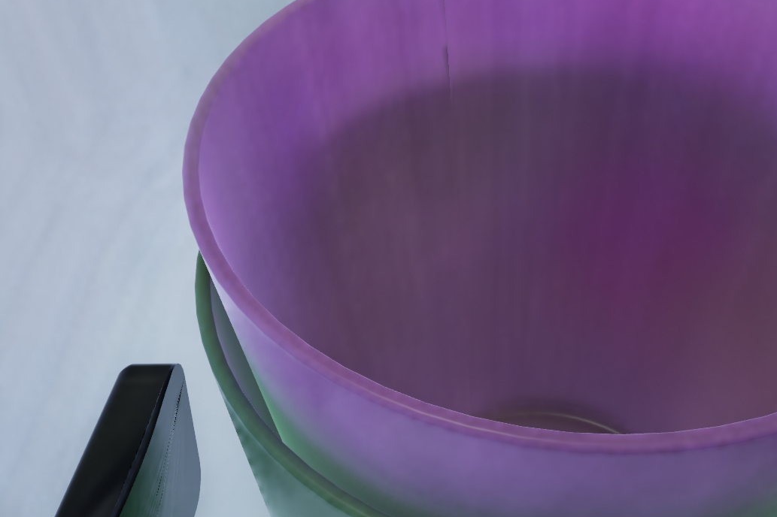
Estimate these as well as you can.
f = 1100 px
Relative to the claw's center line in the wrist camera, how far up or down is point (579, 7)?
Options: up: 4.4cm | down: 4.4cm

up: 4.4cm

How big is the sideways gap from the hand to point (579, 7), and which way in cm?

right: 0.6cm

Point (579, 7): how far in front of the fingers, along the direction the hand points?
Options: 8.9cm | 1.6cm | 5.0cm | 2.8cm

1.6cm

